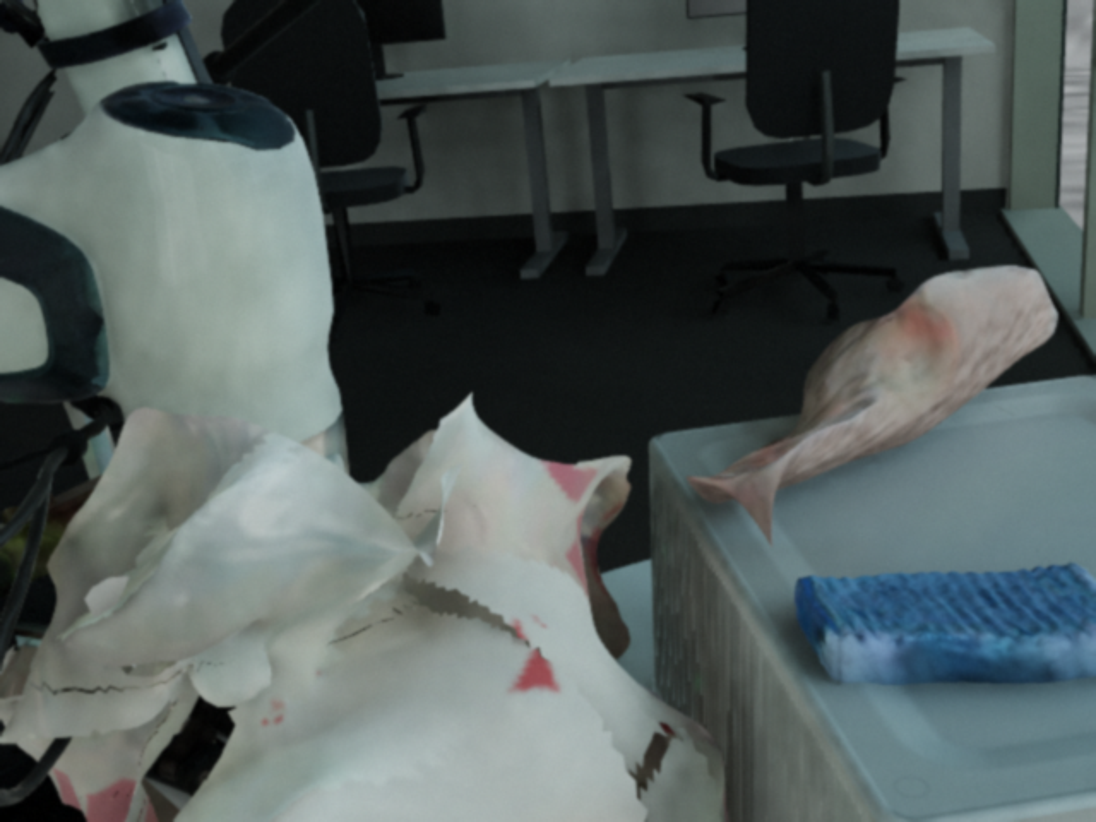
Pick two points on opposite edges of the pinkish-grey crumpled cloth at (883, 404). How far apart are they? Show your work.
Real span ≈ 6.6 cm
Opposite edges: (835, 339), (910, 441)
Span in pixels = √((910 - 835)² + (441 - 339)²) = 127 px
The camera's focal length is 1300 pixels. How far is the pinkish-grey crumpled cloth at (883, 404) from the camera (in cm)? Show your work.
Depth = focal length × real span / span in pixels = 1300 × 6.6 / 127 = 67.6 cm
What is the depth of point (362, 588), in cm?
47.4
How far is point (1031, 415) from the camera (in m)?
0.706
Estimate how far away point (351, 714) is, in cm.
45.5
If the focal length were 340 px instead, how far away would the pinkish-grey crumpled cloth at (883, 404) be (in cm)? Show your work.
Depth = focal length × real span / span in pixels = 340 × 6.6 / 127 = 17.7 cm
